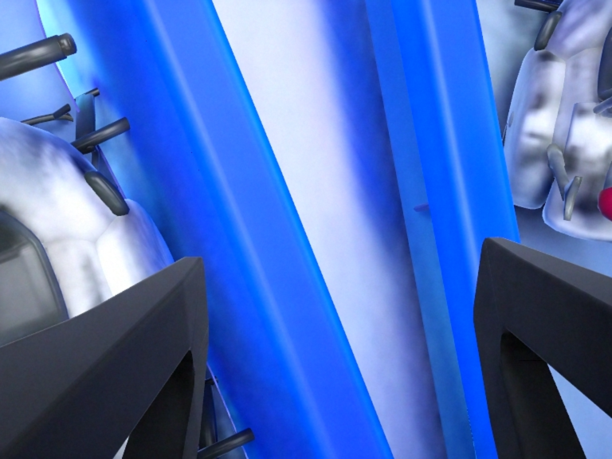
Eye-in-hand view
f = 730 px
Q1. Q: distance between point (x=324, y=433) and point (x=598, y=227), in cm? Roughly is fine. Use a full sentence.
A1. Going straight from point (x=324, y=433) to point (x=598, y=227) covers 12 centimeters.

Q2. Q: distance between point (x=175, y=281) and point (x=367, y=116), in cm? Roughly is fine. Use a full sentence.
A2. Going straight from point (x=175, y=281) to point (x=367, y=116) covers 19 centimeters.

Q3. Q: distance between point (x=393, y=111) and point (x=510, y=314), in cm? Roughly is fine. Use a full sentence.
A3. Going straight from point (x=393, y=111) to point (x=510, y=314) covers 18 centimeters.

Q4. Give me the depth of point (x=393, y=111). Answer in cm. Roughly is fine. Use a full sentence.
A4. The camera sees point (x=393, y=111) at a depth of 26 centimeters.

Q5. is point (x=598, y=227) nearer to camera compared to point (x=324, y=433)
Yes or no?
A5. No

